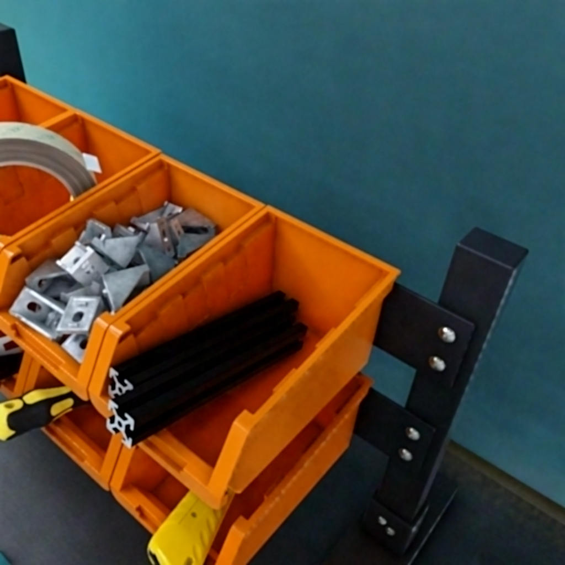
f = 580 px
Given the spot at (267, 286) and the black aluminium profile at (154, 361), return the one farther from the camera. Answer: spot at (267, 286)
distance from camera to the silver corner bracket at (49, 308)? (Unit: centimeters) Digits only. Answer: 38.2
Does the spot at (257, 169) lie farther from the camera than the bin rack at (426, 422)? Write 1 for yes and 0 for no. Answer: 1
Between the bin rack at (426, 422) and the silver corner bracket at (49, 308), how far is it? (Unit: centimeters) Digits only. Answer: 26.7
